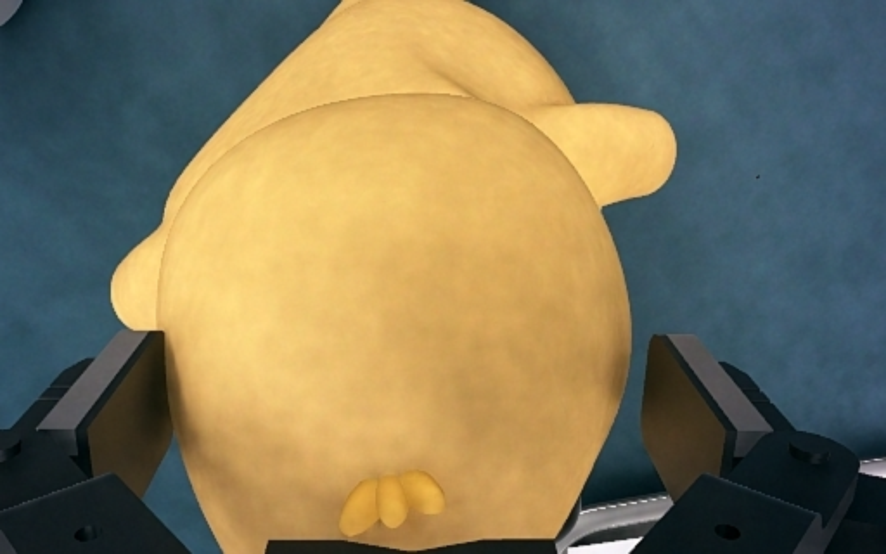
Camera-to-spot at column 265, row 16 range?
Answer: Its depth is about 0.287 m.
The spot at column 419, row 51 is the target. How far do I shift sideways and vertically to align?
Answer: Adjust 0.003 m right and 0.052 m up.
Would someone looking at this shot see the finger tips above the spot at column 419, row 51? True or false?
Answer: False.
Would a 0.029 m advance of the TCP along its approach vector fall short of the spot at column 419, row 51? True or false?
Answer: True.
